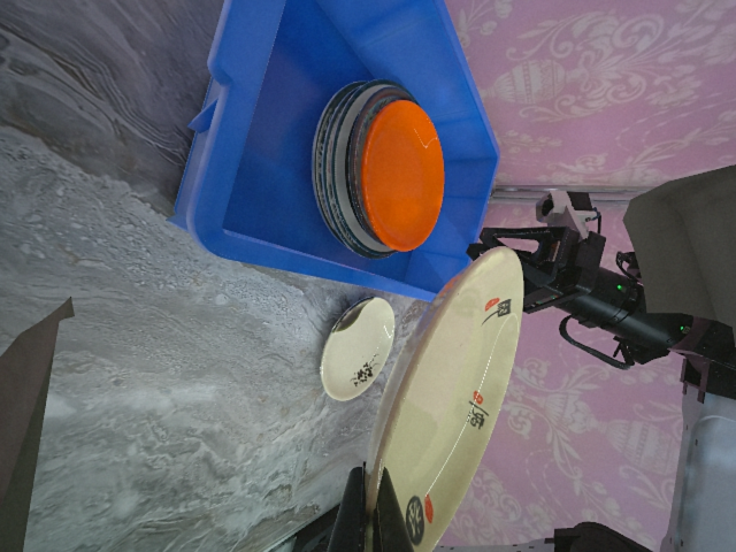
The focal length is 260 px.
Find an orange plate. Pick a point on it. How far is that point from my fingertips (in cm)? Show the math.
Where the fingertips would meet: at (370, 479), depth ≈ 9.2 cm
Orange plate: at (413, 208), depth ≈ 32.0 cm
Forward = object depth − fingertip depth = 32.0 − 9.2 = 22.8 cm
Right of the fingertips ≈ 5.5 cm
Down from the fingertips ≈ -15.4 cm
Total distance = √(forward² + right² + down²) = √(22.8² + 5.5² + (-15.4)²) = 28.1 cm
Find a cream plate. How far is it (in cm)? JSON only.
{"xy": [483, 315], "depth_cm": 16.0}
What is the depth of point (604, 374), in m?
0.532
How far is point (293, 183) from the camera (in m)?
0.248
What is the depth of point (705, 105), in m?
0.353
